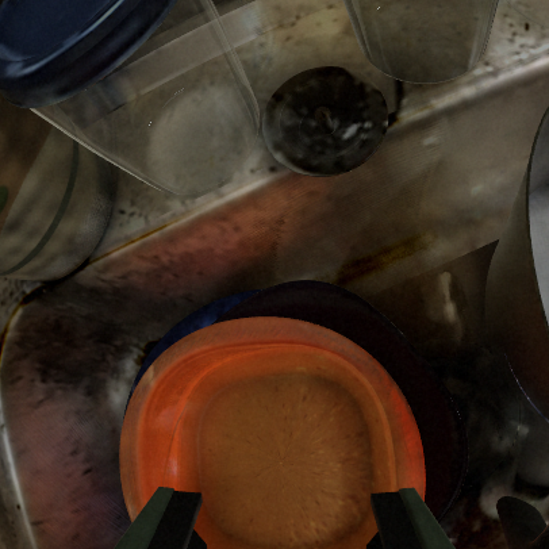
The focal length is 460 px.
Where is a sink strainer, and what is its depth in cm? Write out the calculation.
Location: (304, 111)
Edge pixels: (262, 121), (387, 121)
Apparent size = 387 - 262 = 125 px
Real size ~ 5.6 cm
Distance = focal length * real size / apparent size = 460 * 5.6 / 125 = 20.6 cm
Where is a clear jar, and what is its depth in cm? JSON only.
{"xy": [184, 123], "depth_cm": 15.7}
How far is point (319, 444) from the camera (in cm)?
24.3
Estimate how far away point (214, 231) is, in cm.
22.7
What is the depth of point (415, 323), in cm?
27.5
